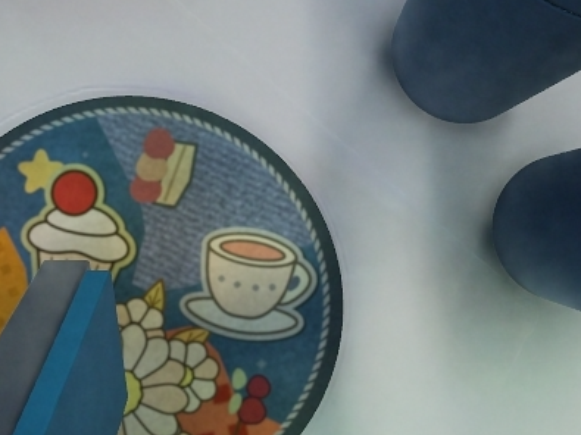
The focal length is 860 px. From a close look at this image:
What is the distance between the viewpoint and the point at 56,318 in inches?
3.92

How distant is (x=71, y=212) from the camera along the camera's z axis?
0.370 m

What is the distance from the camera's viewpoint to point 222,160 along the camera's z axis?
368 mm

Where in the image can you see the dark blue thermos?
(469,36)

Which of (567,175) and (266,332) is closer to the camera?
(567,175)

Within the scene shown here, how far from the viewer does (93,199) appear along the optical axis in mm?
369

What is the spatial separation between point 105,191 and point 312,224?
0.090 meters

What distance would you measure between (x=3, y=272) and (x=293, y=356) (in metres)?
0.128

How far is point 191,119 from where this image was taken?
0.369 m

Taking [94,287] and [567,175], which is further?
[567,175]

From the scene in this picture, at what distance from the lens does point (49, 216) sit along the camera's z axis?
37.0 cm

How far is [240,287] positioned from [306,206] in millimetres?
45

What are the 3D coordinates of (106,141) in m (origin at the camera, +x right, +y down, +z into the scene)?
(-0.079, -0.032, 0.369)

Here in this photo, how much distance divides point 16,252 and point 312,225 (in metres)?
0.126

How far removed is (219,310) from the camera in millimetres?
368

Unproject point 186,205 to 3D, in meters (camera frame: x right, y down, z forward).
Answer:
(-0.045, -0.005, 0.368)

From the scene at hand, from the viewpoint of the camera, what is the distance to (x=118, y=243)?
14.53 inches

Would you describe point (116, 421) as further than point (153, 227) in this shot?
No
